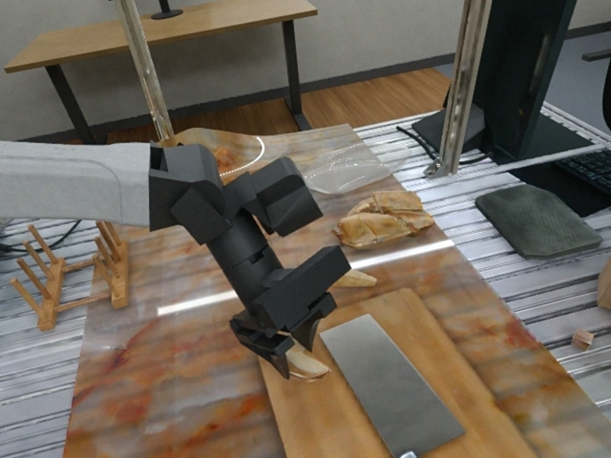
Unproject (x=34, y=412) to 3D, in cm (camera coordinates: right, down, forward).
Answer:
(-35.4, 24.1, 50.4)

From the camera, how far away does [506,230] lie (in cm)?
67.2

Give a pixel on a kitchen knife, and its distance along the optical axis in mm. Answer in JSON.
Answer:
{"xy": [370, 374], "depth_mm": 488}

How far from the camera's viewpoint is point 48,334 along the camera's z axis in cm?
60.0

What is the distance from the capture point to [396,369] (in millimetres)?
493

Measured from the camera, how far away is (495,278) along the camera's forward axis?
2.060ft

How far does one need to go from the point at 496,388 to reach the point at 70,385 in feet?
1.830

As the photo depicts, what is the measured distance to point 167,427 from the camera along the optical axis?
47.7 cm

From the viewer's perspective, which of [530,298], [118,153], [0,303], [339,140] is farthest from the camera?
[339,140]

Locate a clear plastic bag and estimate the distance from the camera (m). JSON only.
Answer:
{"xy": [325, 178], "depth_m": 0.802}

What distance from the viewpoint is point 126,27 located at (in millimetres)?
722

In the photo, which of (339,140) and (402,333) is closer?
(402,333)

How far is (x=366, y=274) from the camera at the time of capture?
24.53 inches

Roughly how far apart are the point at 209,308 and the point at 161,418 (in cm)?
17.1

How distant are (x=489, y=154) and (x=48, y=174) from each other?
0.785 m

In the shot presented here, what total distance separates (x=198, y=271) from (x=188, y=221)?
13.95 inches

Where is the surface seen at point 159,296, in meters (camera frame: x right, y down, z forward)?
(-0.238, 0.110, 0.640)

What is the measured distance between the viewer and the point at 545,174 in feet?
2.609

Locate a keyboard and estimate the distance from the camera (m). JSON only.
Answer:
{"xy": [597, 177], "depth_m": 0.740}

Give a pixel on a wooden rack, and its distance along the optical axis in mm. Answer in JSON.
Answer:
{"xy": [54, 285], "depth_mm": 656}

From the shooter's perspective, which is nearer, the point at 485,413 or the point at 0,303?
the point at 485,413
